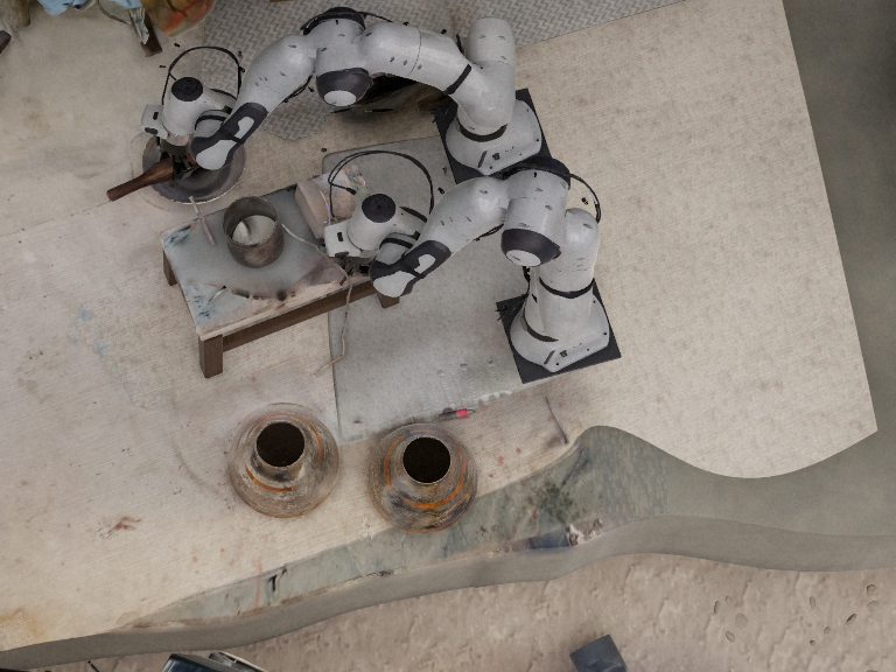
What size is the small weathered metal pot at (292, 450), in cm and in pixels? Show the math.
True span: about 25.4 cm
Endpoints: (227, 462), (340, 462)
Span in pixels = 340 - 227 = 113 px
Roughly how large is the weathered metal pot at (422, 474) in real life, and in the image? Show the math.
True span: about 25.4 cm
Endpoints: (366, 478), (478, 478)
Span in pixels = 478 - 366 = 112 px
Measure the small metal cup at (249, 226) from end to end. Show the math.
True span: about 16.0 cm
Endpoints: (237, 199), (268, 265)
Span in pixels = sqrt((268 - 237)^2 + (265 - 199)^2) = 73 px
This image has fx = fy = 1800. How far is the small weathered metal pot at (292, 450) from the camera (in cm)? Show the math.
Distance = focal length * true span / span in pixels = 1800 * 25.4 / 113 = 404.6 cm
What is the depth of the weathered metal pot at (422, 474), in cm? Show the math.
Distance = focal length * true span / span in pixels = 1800 * 25.4 / 112 = 408.2 cm
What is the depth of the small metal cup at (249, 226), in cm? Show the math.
Distance = focal length * true span / span in pixels = 1800 * 16.0 / 73 = 394.5 cm
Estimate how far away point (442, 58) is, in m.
3.80
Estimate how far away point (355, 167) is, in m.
4.12
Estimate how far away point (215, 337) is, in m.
3.99
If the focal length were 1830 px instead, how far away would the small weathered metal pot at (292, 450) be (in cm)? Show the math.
Distance = focal length * true span / span in pixels = 1830 * 25.4 / 113 = 411.3 cm
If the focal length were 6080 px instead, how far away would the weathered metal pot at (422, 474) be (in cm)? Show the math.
Distance = focal length * true span / span in pixels = 6080 * 25.4 / 112 = 1378.9 cm
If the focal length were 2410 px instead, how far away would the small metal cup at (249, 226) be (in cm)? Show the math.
Distance = focal length * true span / span in pixels = 2410 * 16.0 / 73 = 528.2 cm
